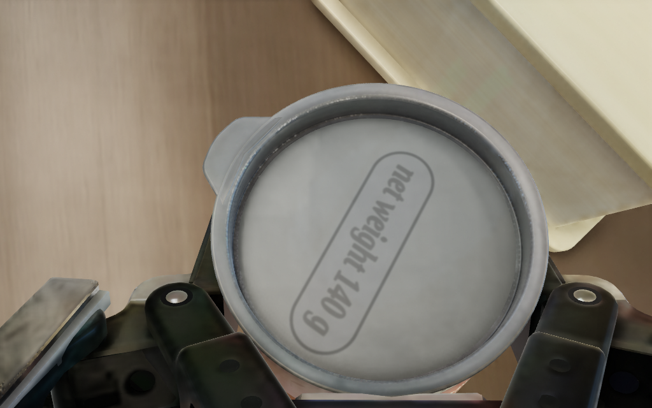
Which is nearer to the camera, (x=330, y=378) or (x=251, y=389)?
(x=251, y=389)

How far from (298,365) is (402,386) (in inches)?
0.74

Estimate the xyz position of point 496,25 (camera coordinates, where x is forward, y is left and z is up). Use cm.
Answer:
(18.5, -4.5, 4.7)

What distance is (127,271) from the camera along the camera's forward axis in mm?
274

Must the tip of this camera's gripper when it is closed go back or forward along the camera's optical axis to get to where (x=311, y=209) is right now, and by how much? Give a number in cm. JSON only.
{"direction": "back", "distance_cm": 3.8}

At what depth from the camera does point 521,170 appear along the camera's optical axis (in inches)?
5.54

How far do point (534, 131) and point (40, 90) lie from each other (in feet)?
0.627

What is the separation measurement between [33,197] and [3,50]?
2.42 inches

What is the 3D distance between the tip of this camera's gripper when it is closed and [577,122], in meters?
0.071

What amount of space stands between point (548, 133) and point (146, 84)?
15.8 centimetres

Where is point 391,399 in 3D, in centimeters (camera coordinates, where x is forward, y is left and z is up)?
(11.1, -1.0, -3.1)

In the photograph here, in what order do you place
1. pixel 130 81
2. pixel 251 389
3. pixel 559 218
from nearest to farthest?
pixel 251 389
pixel 559 218
pixel 130 81

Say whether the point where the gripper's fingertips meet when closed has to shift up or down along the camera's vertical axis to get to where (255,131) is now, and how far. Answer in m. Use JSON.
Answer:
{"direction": "up", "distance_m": 0.024}

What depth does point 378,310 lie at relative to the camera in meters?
0.137

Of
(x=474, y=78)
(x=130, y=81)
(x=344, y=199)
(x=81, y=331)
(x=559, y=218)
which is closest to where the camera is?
(x=81, y=331)

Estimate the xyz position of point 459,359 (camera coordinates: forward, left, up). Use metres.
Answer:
(0.133, -0.025, -0.029)

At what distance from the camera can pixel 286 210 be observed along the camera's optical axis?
14.5 cm

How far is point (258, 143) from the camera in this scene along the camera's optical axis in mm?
143

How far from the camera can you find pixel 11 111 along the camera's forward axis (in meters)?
0.279

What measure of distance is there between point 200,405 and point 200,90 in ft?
0.657

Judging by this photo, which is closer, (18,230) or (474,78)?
(474,78)

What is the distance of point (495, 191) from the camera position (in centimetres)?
14.7

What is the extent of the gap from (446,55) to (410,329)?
0.129 meters

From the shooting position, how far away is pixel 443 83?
0.842 ft

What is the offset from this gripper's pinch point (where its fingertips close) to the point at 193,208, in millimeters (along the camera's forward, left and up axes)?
(95, 63, 7)

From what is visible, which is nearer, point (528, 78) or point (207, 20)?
point (528, 78)

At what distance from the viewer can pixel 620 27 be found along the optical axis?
0.178 metres
